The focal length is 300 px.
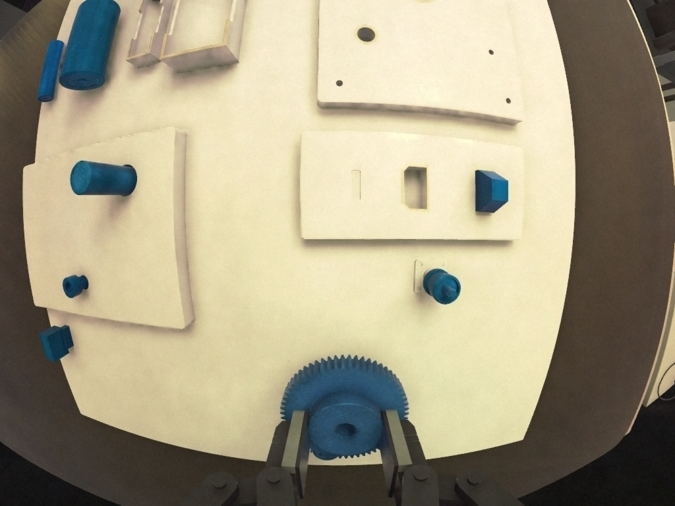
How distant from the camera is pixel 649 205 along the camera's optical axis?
14.9cm

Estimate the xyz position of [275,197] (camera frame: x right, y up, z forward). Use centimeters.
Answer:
(-3.1, 2.8, 14.4)

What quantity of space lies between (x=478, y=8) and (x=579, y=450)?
395 millimetres

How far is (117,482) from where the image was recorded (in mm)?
197

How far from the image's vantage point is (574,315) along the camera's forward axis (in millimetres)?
162

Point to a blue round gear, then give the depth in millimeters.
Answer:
(342, 429), 123 millimeters

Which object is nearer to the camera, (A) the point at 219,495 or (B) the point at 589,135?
(A) the point at 219,495

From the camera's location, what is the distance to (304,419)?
114mm

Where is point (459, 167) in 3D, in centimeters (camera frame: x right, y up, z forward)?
(6.0, 4.2, 13.3)

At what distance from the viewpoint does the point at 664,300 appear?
16.3 cm

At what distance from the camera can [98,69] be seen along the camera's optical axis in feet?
0.370

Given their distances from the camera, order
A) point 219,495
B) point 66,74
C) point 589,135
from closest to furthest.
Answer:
point 219,495
point 66,74
point 589,135

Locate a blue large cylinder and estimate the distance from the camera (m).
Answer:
(101,29), 0.104 m

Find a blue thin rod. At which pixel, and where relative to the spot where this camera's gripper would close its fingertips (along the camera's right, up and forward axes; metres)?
[50, 81], offset (-0.213, 0.208, -0.001)

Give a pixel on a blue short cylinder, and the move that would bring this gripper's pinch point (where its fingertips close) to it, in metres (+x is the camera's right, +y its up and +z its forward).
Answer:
(98,174), offset (-0.109, 0.117, -0.020)

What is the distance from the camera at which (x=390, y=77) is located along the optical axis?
0.411ft

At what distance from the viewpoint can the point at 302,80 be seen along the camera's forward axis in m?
0.134

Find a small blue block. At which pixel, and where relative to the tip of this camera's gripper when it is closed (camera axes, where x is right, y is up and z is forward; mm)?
(492,192), offset (65, 109, 0)

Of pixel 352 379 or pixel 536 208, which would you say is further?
pixel 536 208

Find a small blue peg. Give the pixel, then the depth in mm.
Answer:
[447, 287], 122 mm

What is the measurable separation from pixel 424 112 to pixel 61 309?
26.0cm

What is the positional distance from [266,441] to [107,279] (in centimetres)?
14.5

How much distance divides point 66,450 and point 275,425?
317 mm
